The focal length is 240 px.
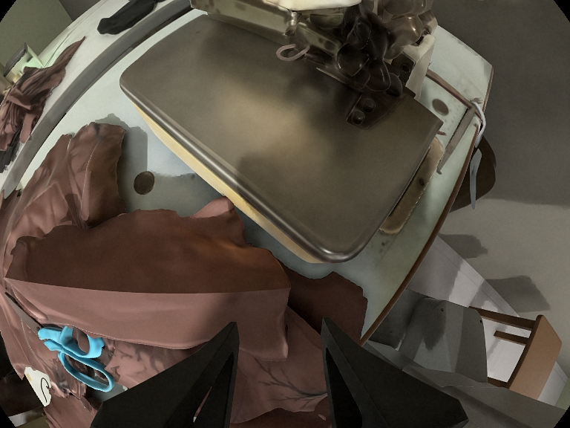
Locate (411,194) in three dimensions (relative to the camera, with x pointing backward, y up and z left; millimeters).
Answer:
(-197, 18, -117)

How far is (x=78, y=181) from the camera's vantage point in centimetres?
16.4

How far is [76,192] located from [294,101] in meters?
0.21

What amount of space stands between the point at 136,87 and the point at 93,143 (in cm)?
13.5

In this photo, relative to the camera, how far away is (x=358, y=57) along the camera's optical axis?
0.10 metres

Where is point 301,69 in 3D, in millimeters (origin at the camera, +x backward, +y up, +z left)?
(-123, 86, -10)

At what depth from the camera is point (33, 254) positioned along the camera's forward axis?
0.340ft

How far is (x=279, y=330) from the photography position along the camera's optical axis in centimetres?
13.4

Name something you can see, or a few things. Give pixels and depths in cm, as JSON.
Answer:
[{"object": "black fabric", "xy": [141, 8], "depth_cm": 31.2}, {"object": "blue scissors", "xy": [55, 335], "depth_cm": 13.2}, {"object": "brown wooden stool", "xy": [502, 319], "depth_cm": 60.3}]

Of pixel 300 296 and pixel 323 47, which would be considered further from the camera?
pixel 300 296

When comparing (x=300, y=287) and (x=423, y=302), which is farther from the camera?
(x=423, y=302)

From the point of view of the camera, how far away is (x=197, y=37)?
0.14 m

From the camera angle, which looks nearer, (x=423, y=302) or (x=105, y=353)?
(x=105, y=353)

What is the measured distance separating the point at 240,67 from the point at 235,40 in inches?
1.32

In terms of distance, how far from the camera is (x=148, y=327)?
0.12 m

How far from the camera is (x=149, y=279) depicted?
11.6 cm

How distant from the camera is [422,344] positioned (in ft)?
1.66

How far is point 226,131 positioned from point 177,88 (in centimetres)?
5.2
